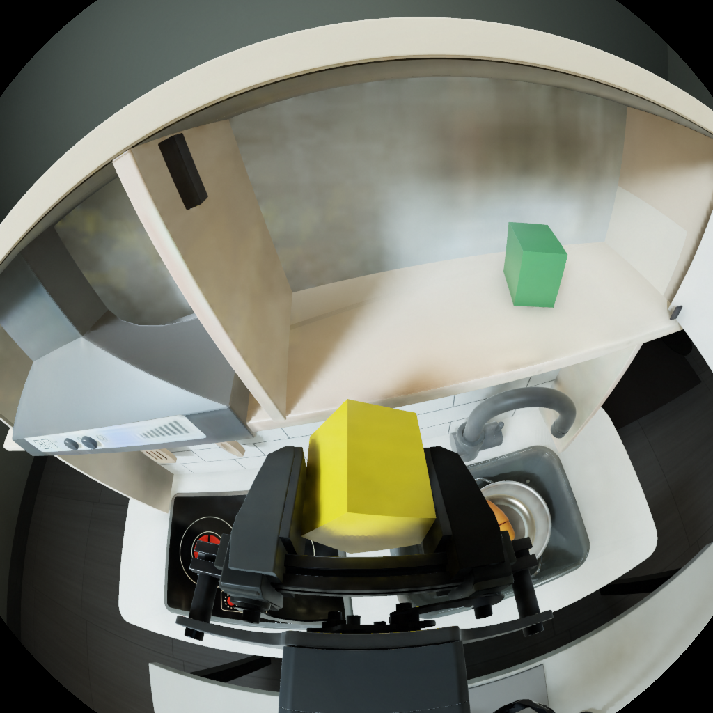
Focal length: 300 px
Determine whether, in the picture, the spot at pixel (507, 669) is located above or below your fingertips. The spot at pixel (507, 669) appears below the fingertips in the picture.
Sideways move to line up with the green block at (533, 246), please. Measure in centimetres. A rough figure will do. Roughly 9 cm to the right for the green block at (533, 246).
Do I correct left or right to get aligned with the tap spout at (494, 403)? The tap spout at (494, 403)? right.
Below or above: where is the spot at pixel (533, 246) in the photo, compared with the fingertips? The spot at pixel (533, 246) appears above the fingertips in the photo.
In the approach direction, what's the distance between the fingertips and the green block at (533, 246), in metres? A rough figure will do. Around 0.08 m to go.
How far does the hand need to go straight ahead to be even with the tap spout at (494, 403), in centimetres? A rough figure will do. Approximately 14 cm.
